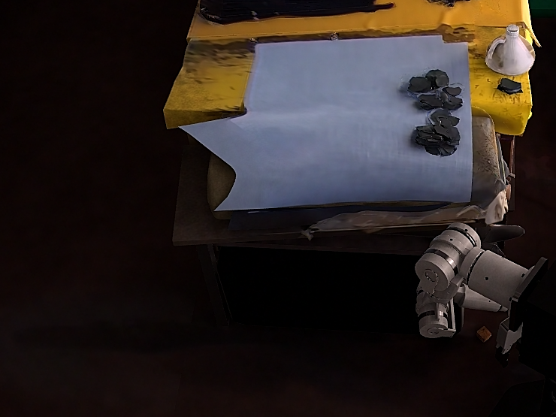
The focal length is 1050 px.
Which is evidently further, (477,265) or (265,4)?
(265,4)

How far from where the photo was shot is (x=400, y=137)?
3321 millimetres

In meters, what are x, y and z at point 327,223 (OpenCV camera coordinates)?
(0.157, 0.048, 3.360)

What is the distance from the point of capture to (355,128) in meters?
3.354

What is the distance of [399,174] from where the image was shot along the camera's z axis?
325.4cm

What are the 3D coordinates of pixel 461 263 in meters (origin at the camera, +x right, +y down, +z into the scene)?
(0.485, 0.145, 2.766)

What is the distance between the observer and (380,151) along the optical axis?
10.796ft

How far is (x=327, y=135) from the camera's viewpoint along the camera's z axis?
3347 millimetres

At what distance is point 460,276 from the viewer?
2746 millimetres

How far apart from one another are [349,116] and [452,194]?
42.8cm

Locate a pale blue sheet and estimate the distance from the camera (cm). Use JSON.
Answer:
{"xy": [351, 137], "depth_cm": 333.3}

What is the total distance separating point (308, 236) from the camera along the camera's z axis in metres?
3.360

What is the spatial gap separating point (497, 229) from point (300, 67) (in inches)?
33.94

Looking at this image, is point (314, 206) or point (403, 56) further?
point (403, 56)

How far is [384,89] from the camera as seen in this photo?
3.492 meters

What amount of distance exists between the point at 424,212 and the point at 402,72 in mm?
519

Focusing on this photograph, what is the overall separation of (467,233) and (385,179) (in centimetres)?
51.6

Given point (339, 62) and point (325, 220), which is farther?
point (339, 62)

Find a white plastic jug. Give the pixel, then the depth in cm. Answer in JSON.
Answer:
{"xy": [500, 54], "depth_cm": 345.8}
